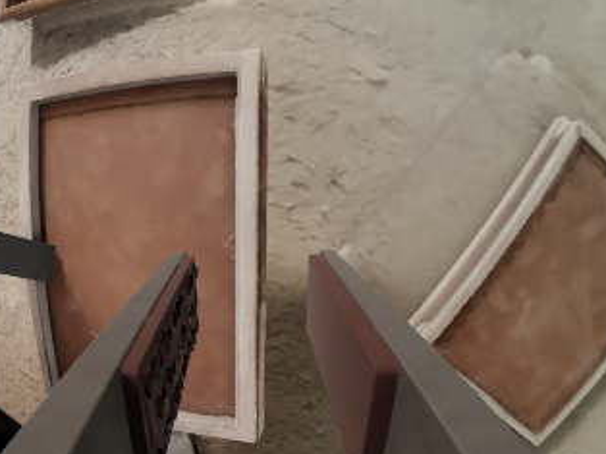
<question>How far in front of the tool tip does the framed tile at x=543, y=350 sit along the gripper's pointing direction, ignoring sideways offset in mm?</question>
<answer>101 mm</answer>
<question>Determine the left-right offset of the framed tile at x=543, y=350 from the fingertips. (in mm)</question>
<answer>194 mm to the right</answer>
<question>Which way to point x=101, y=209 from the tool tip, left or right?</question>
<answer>Left</answer>
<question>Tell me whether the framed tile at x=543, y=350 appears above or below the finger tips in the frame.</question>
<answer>Below</answer>
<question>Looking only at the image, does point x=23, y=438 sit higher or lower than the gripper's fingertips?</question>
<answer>Lower</answer>
